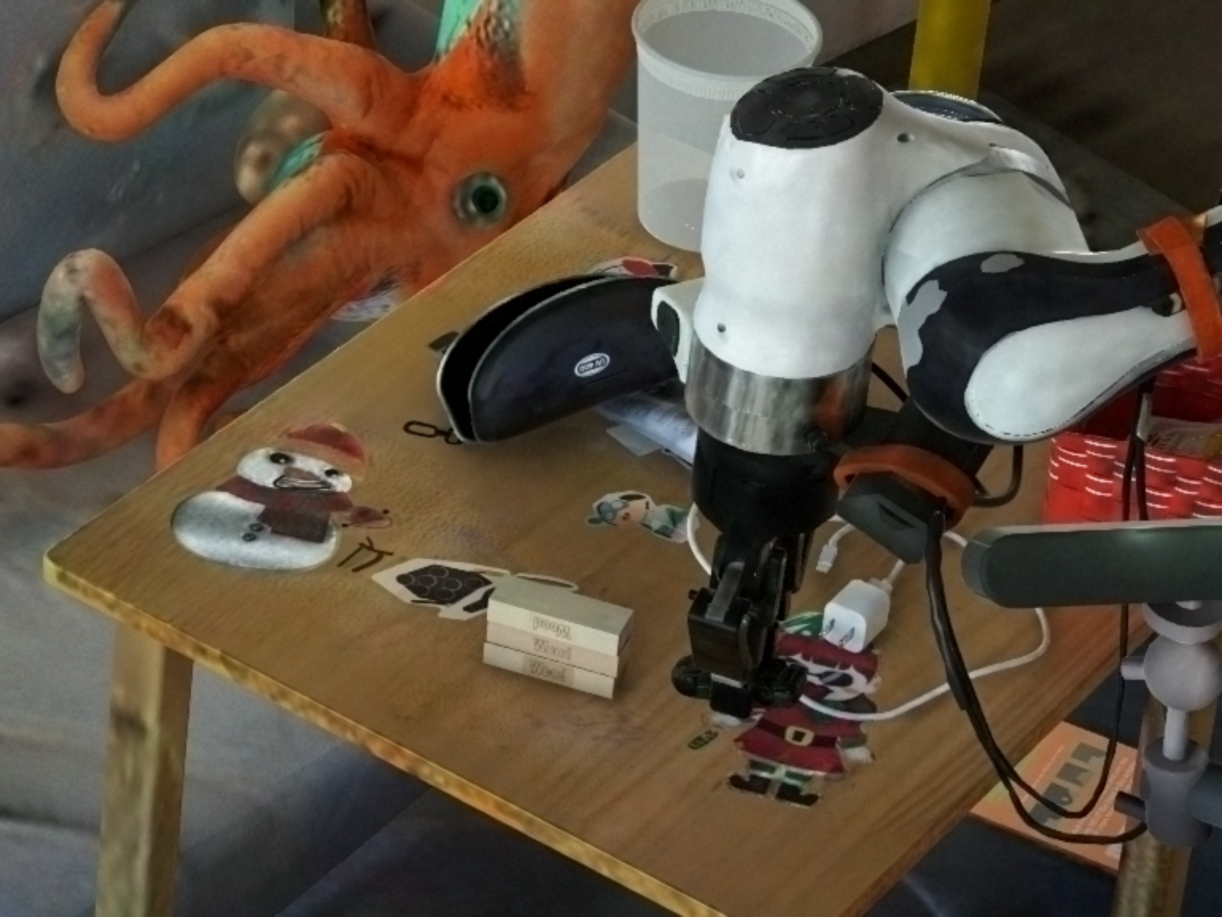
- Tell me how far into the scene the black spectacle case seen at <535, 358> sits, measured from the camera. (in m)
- about 2.48m
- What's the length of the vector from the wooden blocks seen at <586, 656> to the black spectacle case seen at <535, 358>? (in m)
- about 0.22m
